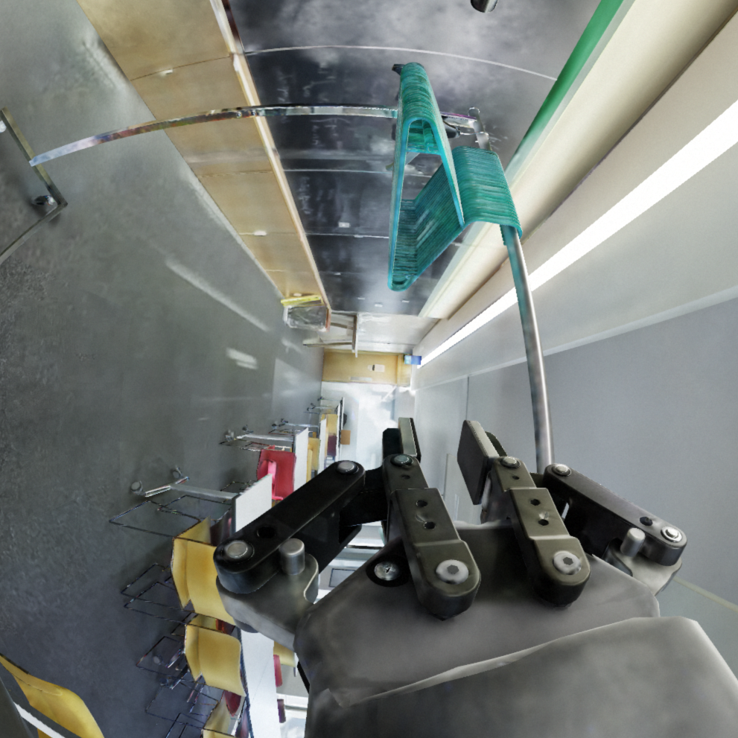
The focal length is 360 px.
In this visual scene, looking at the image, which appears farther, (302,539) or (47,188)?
(47,188)

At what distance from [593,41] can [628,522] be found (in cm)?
190.1

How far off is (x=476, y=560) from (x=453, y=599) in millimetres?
21

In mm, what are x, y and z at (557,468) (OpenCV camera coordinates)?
(65, 34, 111)

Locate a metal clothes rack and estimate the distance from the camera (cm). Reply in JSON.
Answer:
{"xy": [231, 112], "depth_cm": 72.1}

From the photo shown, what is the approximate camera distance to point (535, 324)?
0.494m

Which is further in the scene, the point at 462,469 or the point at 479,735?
the point at 462,469

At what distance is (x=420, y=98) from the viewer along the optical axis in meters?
0.409

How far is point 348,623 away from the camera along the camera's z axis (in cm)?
5.7

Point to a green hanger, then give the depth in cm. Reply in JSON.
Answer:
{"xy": [438, 139], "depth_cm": 41.8}

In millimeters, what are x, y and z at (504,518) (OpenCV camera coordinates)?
(39, 43, 93)

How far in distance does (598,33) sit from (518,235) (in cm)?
141.2

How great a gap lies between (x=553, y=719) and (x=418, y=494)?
70mm

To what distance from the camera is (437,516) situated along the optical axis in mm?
81

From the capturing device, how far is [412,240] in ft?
2.466

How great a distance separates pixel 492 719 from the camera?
23 mm

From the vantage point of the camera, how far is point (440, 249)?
0.636m

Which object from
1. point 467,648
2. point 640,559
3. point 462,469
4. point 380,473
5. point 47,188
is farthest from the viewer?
point 47,188

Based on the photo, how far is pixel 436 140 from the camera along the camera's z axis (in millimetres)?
421
